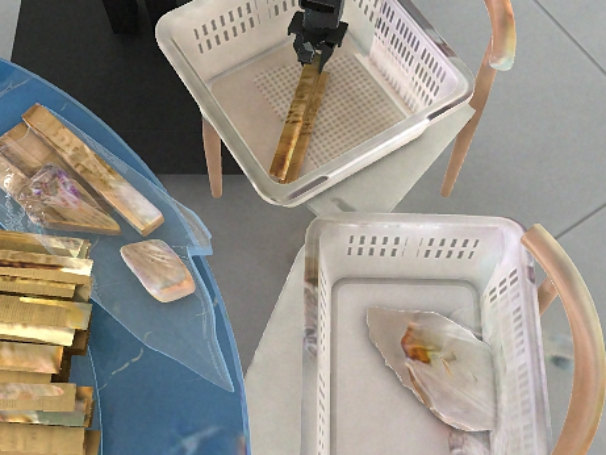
Depth reading at the chopstick sleeve near (x=287, y=143)? Reply in plain English. -> Close to 1.41 metres.
Depth reading at the surface at (x=522, y=59)? Reply in plain English. -> Close to 2.10 metres.
Depth reading at the surface at (x=581, y=104)? Reply in plain English. -> Close to 2.04 metres.
Depth reading at the surface at (x=264, y=72)? Reply in plain English. -> Close to 1.55 metres.
Depth reading at the surface at (x=322, y=19)? Reply in plain English. -> Close to 1.35 metres.
Depth reading at the surface at (x=196, y=87)? Reply in plain English. -> Close to 1.33 metres.
Work out how far the surface at (x=249, y=72) is from the camera's viewpoint. Reply in plain English. -> It's 1.55 metres away.
